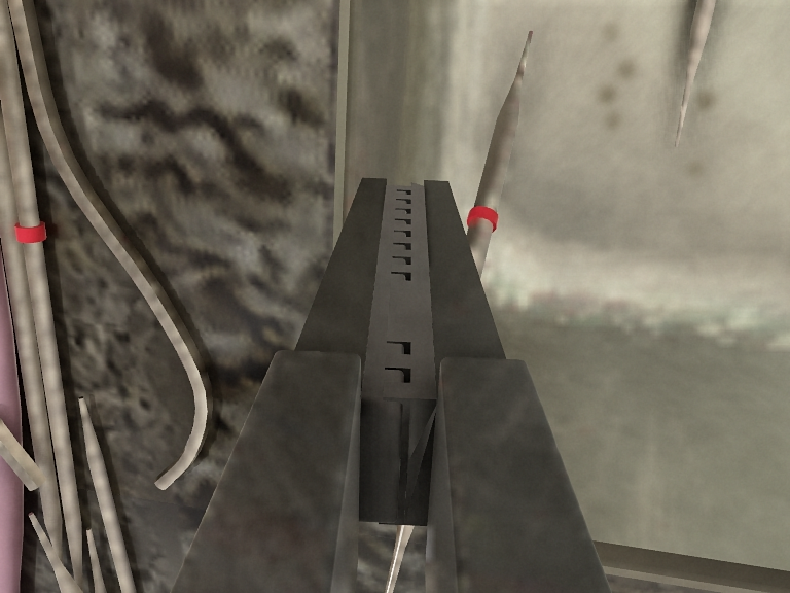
Q1. What is the separation between the fingertips and the thin metal instrument near x=105, y=219? A rough figure will do. Write numbers in words.
A1. Six centimetres.

Q2. How far above or below the gripper's pointing line is the spot at x=618, y=280 in the wrist camera image? A rough figure will do. Write numbers in words.
A2. Six centimetres down.

Q3. I need to point straight at the spot at x=308, y=12. How much left/right, how much up/down? A rough figure will do. Write numbers in words.
A3. Two centimetres left / three centimetres up.

Q4. What is the remaining forward travel for the fingers to reach the spot at x=407, y=181? A rough figure will do. Write numbers in words.
A4. Eleven centimetres.

Q5. What is the fingertip distance to the dental scaler near x=500, y=150? A rough figure will do. Write numbers in words.
A5. Eight centimetres.

